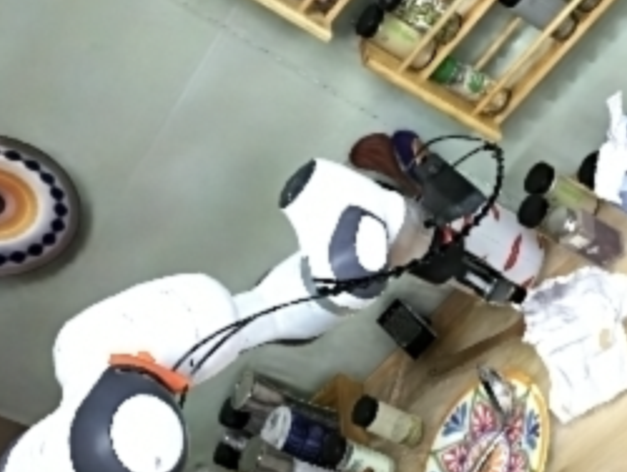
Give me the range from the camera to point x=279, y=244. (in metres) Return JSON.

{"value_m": 1.87}

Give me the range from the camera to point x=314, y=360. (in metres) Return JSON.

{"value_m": 2.04}

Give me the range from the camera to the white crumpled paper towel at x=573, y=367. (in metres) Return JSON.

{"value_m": 1.59}

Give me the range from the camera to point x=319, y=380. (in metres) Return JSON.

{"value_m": 2.07}

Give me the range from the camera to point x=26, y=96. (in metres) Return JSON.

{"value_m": 1.67}

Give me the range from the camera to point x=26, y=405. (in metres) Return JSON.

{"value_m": 2.07}

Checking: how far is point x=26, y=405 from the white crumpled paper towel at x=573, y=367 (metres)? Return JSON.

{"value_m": 0.95}

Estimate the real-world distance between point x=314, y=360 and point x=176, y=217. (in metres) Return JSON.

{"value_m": 0.38}

